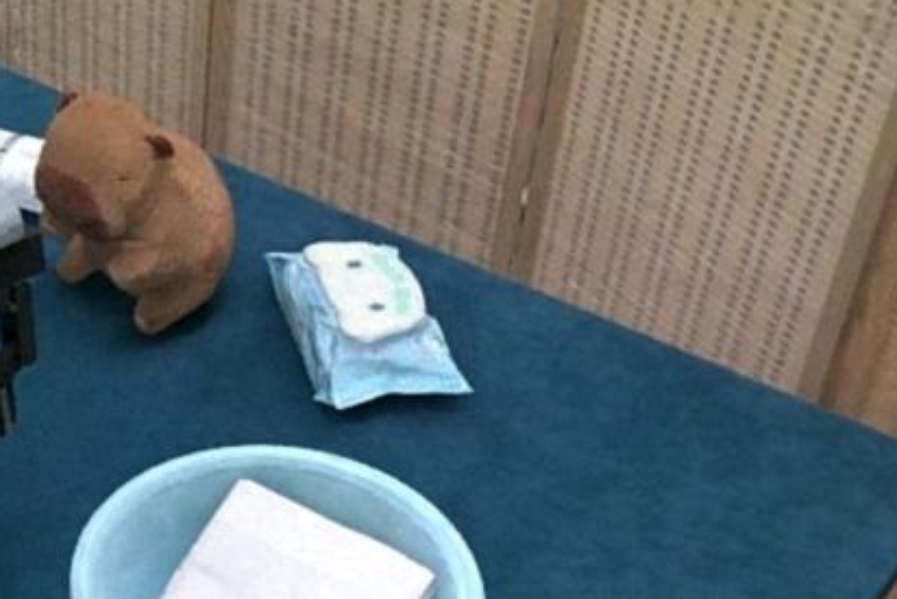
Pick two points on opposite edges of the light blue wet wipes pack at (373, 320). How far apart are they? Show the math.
Actual size ≈ 10.4 cm
Opposite edges: (299, 348), (424, 302)
Size in pixels = sqrt((424 - 299)^2 + (348 - 302)^2) = 133 px
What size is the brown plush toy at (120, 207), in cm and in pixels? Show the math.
Actual size ≈ 17.6 cm
Opposite edges: (39, 157), (224, 272)
Size in pixels = sqrt((224 - 39)^2 + (272 - 157)^2) = 218 px
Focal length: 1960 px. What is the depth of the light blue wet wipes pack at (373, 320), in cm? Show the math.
Distance = focal length * actual size / size in pixels = 1960 * 10.4 / 133 = 153.3 cm
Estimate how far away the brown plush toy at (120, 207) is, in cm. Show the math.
Distance = focal length * actual size / size in pixels = 1960 * 17.6 / 218 = 158.2 cm
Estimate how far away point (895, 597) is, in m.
1.944
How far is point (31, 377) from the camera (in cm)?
152.0
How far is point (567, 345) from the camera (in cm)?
158.3
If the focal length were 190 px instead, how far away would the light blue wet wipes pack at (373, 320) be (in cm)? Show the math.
Distance = focal length * actual size / size in pixels = 190 * 10.4 / 133 = 14.9 cm
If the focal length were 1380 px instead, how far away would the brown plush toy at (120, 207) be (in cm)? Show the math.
Distance = focal length * actual size / size in pixels = 1380 * 17.6 / 218 = 111.4 cm
